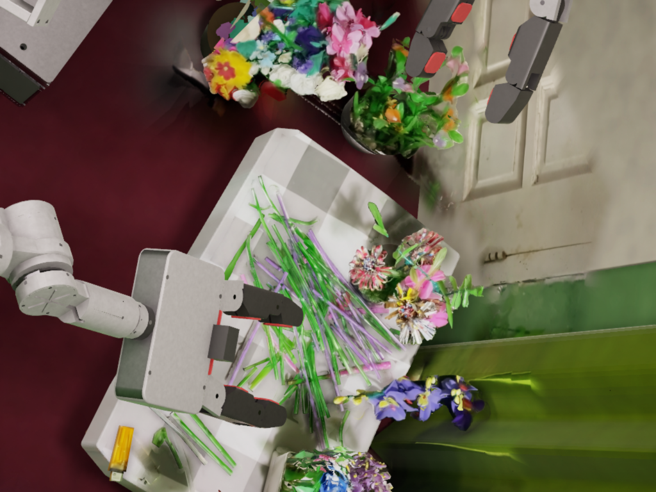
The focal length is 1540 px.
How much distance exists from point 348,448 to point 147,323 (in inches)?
30.93

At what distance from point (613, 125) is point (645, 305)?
0.289 metres

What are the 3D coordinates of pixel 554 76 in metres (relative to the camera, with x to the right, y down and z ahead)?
(0.357, -0.267, 2.435)

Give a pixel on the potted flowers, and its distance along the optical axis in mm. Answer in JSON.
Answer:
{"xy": [381, 268], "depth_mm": 2299}

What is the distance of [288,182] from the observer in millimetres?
2436

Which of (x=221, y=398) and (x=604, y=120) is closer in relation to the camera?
(x=221, y=398)

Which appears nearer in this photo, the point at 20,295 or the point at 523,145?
the point at 20,295

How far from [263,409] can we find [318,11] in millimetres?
857

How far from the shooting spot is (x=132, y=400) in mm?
1733

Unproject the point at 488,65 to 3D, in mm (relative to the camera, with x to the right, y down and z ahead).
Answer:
(275, -309, 2645)

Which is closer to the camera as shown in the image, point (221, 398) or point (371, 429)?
point (221, 398)

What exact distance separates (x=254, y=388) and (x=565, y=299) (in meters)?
0.494

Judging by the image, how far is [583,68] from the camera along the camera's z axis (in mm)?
2357

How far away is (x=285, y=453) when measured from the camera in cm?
234.0

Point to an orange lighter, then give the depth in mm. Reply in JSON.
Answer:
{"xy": [122, 439], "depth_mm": 2275}

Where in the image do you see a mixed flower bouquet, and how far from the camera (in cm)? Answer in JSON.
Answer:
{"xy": [261, 27], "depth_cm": 253.5}

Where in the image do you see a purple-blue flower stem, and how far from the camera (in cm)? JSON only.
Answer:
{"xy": [385, 403], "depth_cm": 241.7}

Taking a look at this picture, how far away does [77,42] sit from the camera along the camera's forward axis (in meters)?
2.176

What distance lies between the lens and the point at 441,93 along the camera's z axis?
257.4cm

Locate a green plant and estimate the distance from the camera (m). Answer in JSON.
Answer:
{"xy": [386, 114], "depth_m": 2.610}

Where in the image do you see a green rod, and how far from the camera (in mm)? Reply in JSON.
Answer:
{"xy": [323, 288], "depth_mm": 2425}

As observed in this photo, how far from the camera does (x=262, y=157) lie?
242.3 centimetres

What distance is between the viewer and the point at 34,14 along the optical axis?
1.360m
